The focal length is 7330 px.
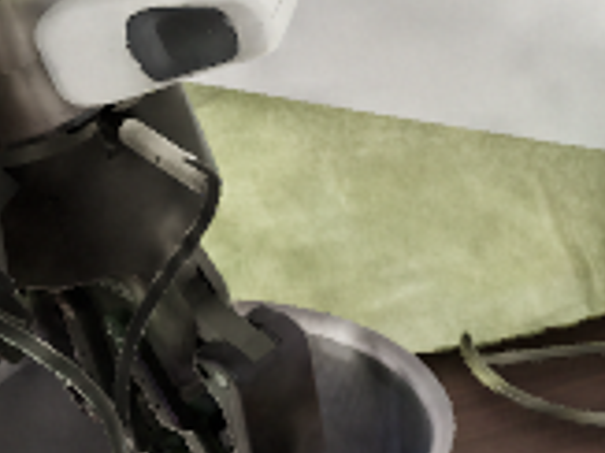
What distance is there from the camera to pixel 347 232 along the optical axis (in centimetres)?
240.6

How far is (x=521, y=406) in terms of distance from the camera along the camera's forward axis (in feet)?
7.764

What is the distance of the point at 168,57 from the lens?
2.086m

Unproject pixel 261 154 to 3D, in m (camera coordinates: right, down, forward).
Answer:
(-0.013, -0.024, 2.405)

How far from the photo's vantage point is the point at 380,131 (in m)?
2.422

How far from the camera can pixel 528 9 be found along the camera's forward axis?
96.49 inches

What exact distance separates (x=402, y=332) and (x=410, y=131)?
0.073 meters

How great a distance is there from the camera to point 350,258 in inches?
94.59

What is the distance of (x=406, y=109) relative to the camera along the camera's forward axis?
2386mm

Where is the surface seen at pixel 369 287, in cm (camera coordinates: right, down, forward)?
(2.2, 2.0, 240.0)

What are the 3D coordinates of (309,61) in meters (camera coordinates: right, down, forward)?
(0.002, -0.054, 2.407)

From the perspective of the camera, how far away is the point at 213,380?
213.0 centimetres

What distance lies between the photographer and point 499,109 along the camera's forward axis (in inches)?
94.27
